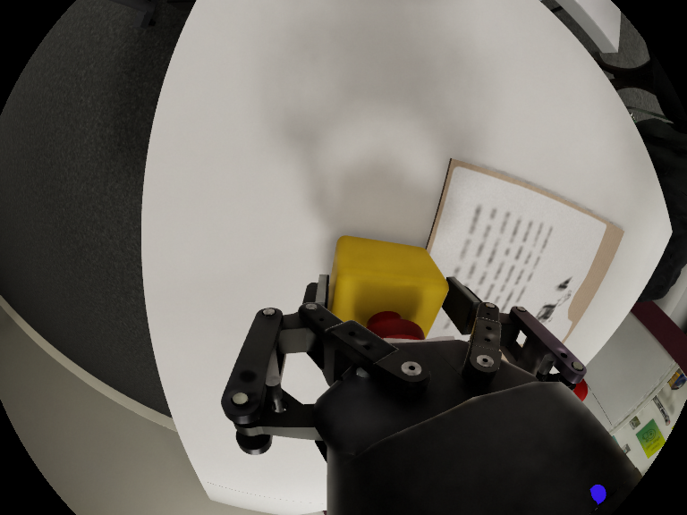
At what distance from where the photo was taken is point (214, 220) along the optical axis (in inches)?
6.95

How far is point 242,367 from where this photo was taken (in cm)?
7.5

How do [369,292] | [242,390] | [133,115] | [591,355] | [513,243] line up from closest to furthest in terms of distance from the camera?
[242,390] < [369,292] < [513,243] < [591,355] < [133,115]

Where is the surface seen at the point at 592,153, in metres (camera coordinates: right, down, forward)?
(0.239, -0.100, 0.147)

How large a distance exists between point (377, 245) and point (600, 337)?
0.498 meters

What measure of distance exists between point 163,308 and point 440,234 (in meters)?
0.272

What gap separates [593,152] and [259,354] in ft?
1.013

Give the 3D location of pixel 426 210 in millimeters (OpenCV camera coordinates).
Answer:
(60, -34, 178)

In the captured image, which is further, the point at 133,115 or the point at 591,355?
the point at 133,115

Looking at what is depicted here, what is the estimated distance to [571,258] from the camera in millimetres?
198

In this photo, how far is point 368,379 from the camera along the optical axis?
7.4 cm

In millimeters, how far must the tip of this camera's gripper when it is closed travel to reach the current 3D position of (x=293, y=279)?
76

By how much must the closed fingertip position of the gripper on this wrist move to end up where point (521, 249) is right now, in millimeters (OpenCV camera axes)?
(131, -26, 20)

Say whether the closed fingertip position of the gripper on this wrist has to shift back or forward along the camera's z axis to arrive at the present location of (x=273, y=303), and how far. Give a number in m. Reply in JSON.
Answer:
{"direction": "forward", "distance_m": 0.043}

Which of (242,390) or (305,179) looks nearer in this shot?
(242,390)

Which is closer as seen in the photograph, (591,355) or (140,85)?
(591,355)

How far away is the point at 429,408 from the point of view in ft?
0.203

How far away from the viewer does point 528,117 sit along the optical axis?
0.140m

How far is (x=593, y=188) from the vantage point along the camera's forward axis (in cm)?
16.4

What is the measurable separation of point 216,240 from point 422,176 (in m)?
0.162

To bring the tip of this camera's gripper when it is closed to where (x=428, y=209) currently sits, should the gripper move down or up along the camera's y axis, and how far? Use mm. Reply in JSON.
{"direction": "up", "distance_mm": 54}

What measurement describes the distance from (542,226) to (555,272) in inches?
2.66

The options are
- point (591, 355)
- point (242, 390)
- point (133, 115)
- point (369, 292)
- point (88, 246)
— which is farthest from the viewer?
point (88, 246)

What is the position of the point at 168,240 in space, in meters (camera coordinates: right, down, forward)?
(-0.149, -0.015, 0.182)

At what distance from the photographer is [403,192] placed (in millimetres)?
171

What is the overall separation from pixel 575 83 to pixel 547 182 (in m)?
0.103

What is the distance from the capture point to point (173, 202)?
0.168 m
